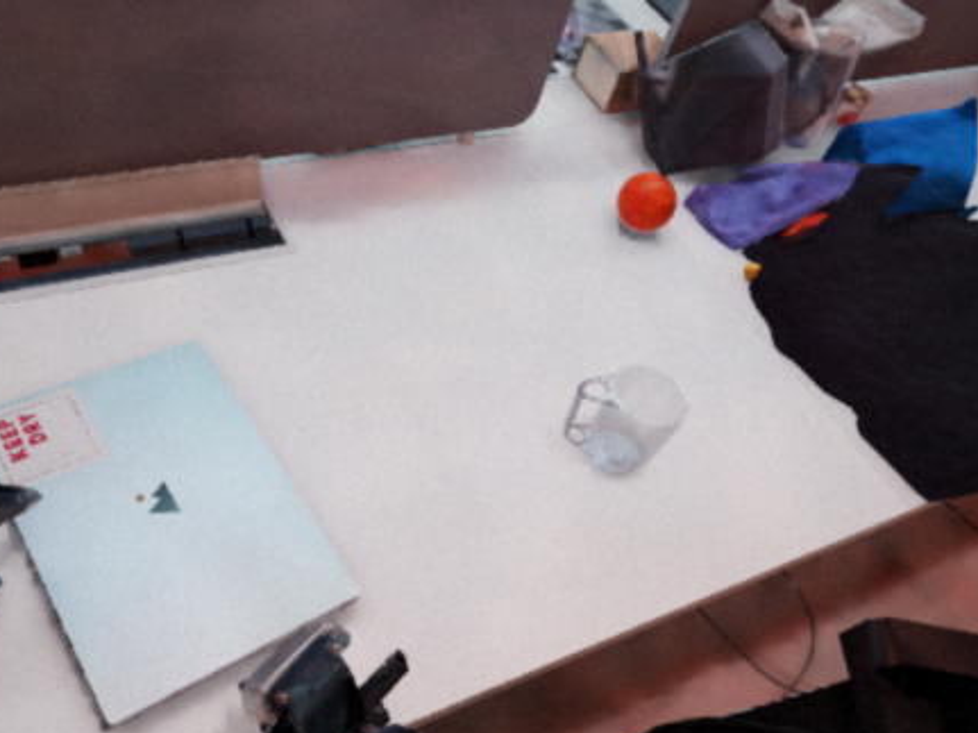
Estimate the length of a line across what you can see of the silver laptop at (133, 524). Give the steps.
Real span ≈ 22.6 cm
Edge pixels: (38, 575), (272, 452)
Span in pixels = √((272 − 38)² + (575 − 452)²) = 264 px
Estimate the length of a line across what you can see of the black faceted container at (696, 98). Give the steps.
Real span ≈ 20.1 cm
Edge pixels: (640, 103), (785, 91)
Span in pixels = √((785 − 640)² + (103 − 91)²) = 145 px
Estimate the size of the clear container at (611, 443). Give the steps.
Real span ≈ 11.2 cm
Edge pixels: (585, 452), (664, 373)
Span in pixels = √((664 − 585)² + (452 − 373)²) = 112 px
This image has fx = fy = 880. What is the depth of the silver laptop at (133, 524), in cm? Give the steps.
Distance = focal length × real span / span in pixels = 880 × 22.6 / 264 = 75.3 cm
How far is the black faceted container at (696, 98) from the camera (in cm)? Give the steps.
Distance = focal length × real span / span in pixels = 880 × 20.1 / 145 = 122.0 cm
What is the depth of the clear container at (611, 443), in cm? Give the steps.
Distance = focal length × real span / span in pixels = 880 × 11.2 / 112 = 88.0 cm
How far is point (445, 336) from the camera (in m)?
0.993
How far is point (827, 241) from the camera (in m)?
1.203
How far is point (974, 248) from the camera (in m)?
1.215
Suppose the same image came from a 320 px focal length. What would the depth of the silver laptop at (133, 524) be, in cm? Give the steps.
Distance = focal length × real span / span in pixels = 320 × 22.6 / 264 = 27.4 cm
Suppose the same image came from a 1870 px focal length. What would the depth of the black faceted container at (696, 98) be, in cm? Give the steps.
Distance = focal length × real span / span in pixels = 1870 × 20.1 / 145 = 259.2 cm
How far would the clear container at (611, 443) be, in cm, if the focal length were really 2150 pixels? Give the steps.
Distance = focal length × real span / span in pixels = 2150 × 11.2 / 112 = 215.0 cm
